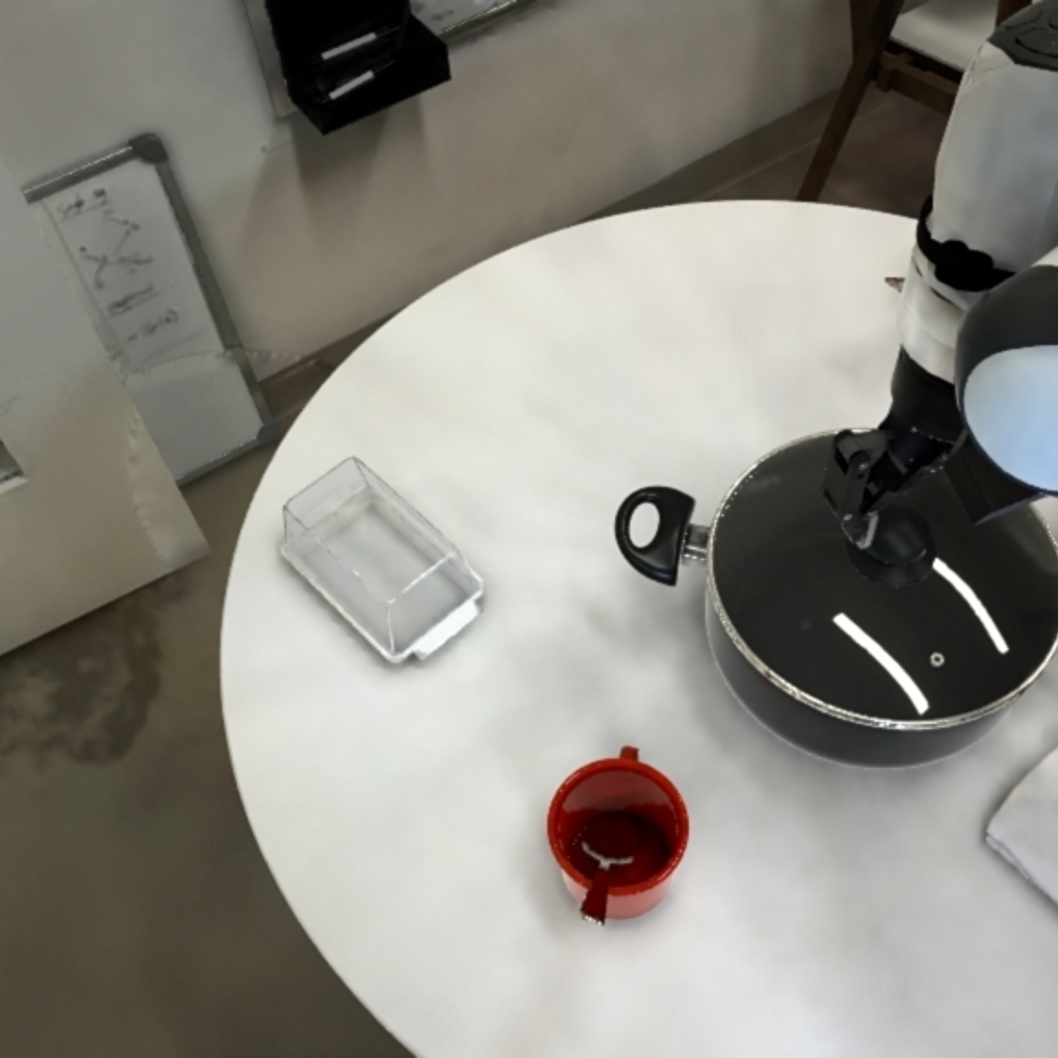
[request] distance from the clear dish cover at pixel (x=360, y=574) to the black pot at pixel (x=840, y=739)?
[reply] 367 mm.
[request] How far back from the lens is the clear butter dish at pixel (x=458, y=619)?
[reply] 902 mm.
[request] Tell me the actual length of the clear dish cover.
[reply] 152 mm.
